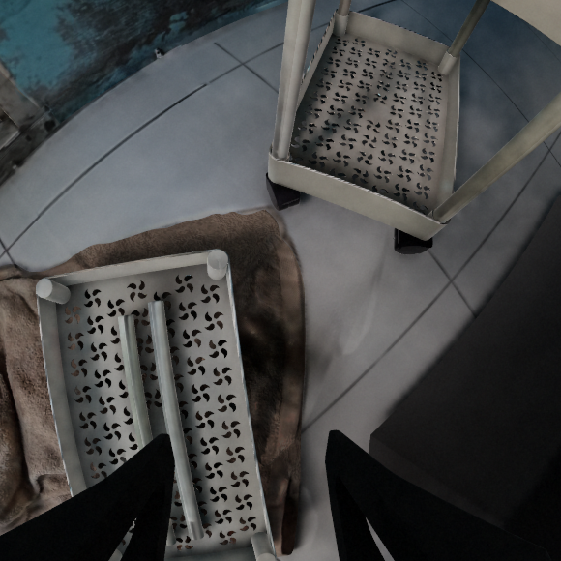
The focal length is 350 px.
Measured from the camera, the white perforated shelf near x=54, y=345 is 288mm away.
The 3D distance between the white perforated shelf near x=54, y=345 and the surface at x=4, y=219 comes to 204mm.
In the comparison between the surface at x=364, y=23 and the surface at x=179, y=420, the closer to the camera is the surface at x=179, y=420.
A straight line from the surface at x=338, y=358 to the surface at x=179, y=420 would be 182mm long.
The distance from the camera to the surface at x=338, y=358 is 376mm.
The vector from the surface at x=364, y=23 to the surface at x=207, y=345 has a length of 498mm.
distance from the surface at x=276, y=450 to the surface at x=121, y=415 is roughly 164mm
